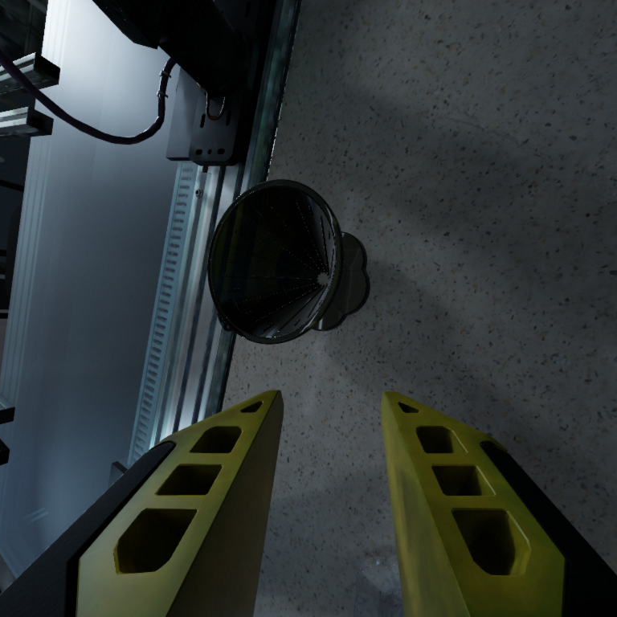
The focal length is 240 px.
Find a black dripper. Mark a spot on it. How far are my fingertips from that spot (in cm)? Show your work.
Where the fingertips would meet: pixel (331, 401), depth ≈ 9.7 cm
Black dripper: pixel (245, 267), depth ≈ 19.1 cm
Forward = object depth − fingertip depth = 19.1 − 9.7 = 9.4 cm
Right of the fingertips ≈ -7.1 cm
Down from the fingertips ≈ -6.8 cm
Total distance = √(forward² + right² + down²) = √(9.4² + (-7.1)² + (-6.8)²) = 13.6 cm
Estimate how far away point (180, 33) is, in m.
0.21
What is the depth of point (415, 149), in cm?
20.4
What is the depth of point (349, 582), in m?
0.22
